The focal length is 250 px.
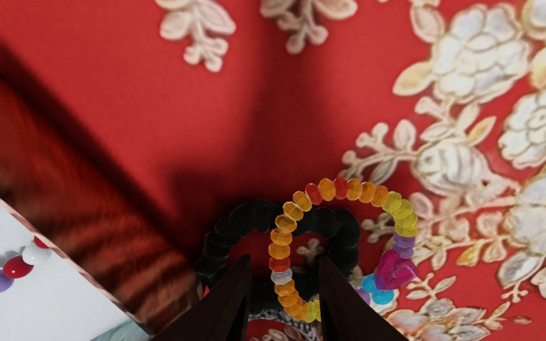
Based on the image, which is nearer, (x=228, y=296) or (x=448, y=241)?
(x=228, y=296)

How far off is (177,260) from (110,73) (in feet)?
0.261

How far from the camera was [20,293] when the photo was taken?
134mm

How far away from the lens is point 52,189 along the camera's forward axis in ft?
0.265

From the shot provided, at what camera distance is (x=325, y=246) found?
0.382ft

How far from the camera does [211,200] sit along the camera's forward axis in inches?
4.32

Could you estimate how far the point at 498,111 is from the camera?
3.55 inches

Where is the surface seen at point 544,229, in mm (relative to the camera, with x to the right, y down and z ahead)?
(115, 25, 108)

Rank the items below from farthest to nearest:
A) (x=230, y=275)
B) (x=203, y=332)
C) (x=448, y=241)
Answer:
(x=448, y=241), (x=230, y=275), (x=203, y=332)

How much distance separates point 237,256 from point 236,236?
24 millimetres

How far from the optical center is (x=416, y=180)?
0.334 feet

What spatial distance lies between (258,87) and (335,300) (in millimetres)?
72

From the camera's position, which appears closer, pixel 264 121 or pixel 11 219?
pixel 264 121

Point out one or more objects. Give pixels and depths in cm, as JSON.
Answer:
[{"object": "black scrunchie", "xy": [252, 218], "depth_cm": 9.9}, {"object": "orange bead bracelet", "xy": [398, 261], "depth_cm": 10.7}]

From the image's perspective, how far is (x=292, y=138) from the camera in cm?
9.7

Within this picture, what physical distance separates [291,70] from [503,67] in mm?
71

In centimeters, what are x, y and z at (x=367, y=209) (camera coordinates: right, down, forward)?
(4.0, 1.7, 10.8)

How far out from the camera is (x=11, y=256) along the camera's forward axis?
0.124 meters
